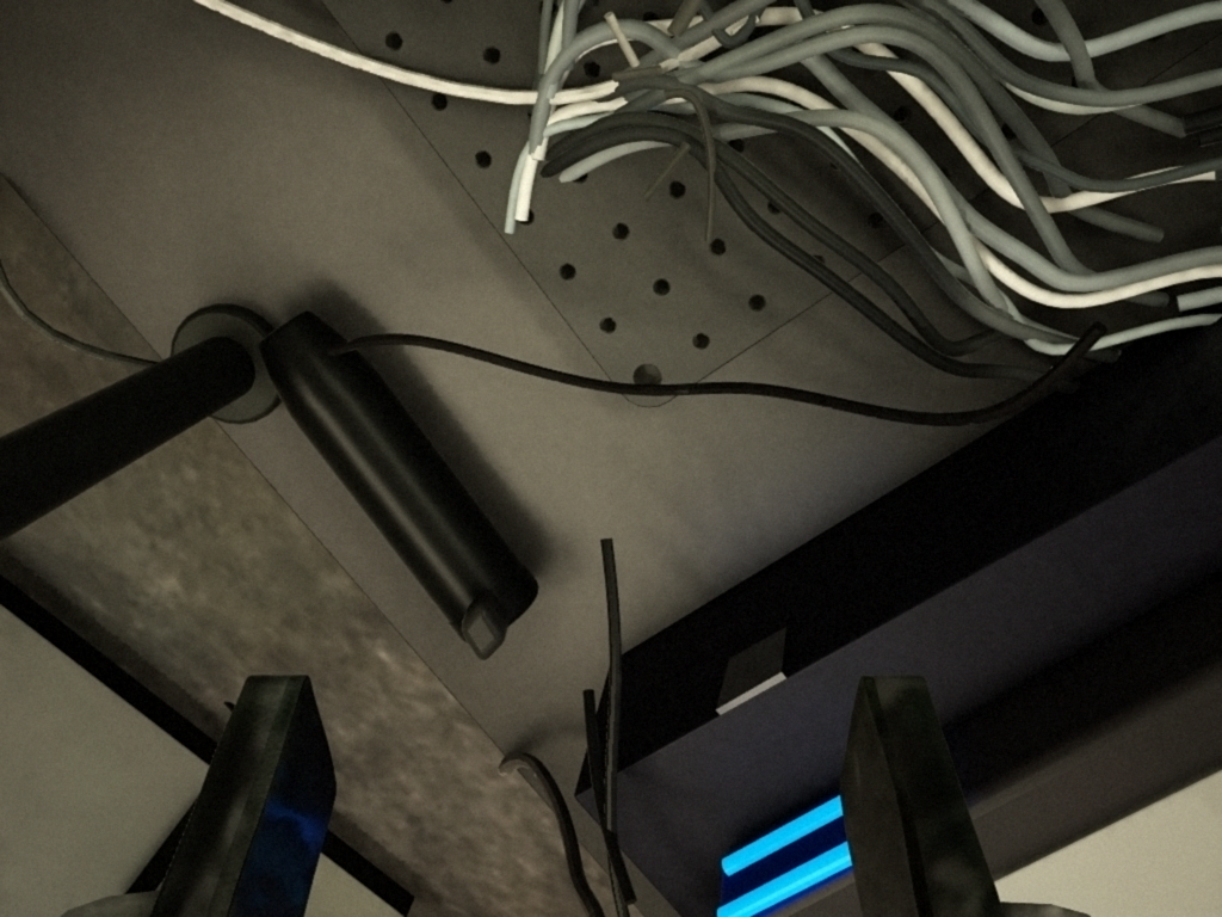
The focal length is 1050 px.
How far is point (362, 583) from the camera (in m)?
0.48
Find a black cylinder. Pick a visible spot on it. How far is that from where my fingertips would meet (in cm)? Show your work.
Where the fingertips would meet: pixel (584, 698), depth ≈ 12.7 cm
Black cylinder: pixel (438, 506), depth ≈ 42.1 cm
Ahead = object depth - fingertip depth = 42.1 - 12.7 = 29.4 cm
Right of the fingertips ≈ -6.6 cm
Down from the fingertips ≈ -1.0 cm
Distance = sqrt(ahead^2 + right^2 + down^2) = sqrt(29.4^2 + (-6.6)^2 + (-1.0)^2) = 30.1 cm
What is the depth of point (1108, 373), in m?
0.38
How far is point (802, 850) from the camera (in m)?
0.35
